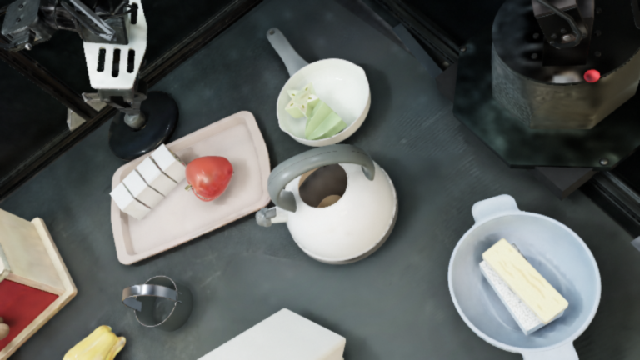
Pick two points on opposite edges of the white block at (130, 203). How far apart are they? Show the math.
Real span ≈ 5.0 cm
Edges: (114, 189), (144, 216)
Span in the image = sqrt((144 - 114)^2 + (216 - 189)^2) = 40 px
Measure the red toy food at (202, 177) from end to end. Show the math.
Real span ≈ 5.4 cm
Edges: (186, 177), (232, 177)
Span in the image = 232 - 186 = 46 px
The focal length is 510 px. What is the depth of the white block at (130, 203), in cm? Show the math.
Distance from the camera = focal length * real span / span in the image = 510 * 5.0 / 40 = 63.8 cm
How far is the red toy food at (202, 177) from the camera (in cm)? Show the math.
Distance from the camera = focal length * real span / span in the image = 510 * 5.4 / 46 = 59.9 cm
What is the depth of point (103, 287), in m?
0.64
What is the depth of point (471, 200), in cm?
52.9
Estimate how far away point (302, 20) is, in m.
0.72
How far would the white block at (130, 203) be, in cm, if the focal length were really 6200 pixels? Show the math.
Distance from the camera = focal length * real span / span in the image = 6200 * 5.0 / 40 = 775.0 cm
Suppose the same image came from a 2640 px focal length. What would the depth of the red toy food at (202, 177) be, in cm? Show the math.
Distance from the camera = focal length * real span / span in the image = 2640 * 5.4 / 46 = 309.9 cm
